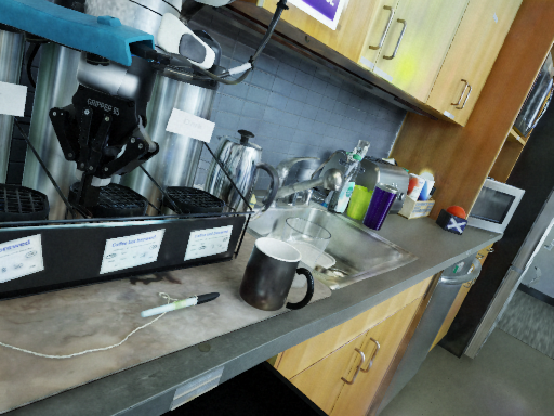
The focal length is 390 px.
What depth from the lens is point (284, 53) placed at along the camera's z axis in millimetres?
1217

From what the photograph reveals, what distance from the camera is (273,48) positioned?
1174 millimetres

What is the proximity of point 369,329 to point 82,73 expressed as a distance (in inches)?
35.93

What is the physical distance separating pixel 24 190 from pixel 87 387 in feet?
0.95

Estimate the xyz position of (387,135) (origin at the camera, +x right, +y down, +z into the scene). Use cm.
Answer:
(57.3, -37.2, 203.1)

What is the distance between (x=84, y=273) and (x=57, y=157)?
19.0 cm

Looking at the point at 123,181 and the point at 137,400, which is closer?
the point at 137,400

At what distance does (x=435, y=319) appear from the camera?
67.61 inches

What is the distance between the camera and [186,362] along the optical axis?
48.9 cm

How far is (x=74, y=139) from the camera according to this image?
0.43 meters

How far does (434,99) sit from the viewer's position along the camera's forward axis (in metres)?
1.45

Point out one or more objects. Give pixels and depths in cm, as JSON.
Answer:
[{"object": "black rack", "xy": [207, 241], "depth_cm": 70.2}, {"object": "cabinet door", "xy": [324, 378], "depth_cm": 92.2}, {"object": "dishwasher door", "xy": [435, 296], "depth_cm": 148.0}]

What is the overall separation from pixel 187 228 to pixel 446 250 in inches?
44.46

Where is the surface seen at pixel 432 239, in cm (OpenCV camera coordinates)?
(61.4, 12.6, 155.3)

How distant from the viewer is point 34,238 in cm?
47.2

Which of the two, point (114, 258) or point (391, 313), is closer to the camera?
point (114, 258)

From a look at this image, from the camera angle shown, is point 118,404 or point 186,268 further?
point 186,268

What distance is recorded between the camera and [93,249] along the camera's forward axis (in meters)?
0.54
